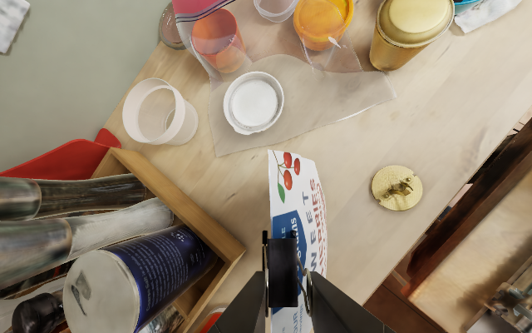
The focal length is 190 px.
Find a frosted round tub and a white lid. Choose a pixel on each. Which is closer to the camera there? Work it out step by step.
Frosted round tub: pixel (171, 116), depth ≈ 33.9 cm
White lid: pixel (257, 108), depth ≈ 28.7 cm
Compare the depths: 28.7 < 33.9
Answer: white lid
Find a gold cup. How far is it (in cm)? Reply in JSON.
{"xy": [389, 57], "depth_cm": 22.7}
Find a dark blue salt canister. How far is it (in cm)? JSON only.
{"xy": [159, 281], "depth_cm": 17.6}
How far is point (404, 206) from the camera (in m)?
0.241
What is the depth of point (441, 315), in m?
0.267
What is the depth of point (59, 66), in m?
0.278
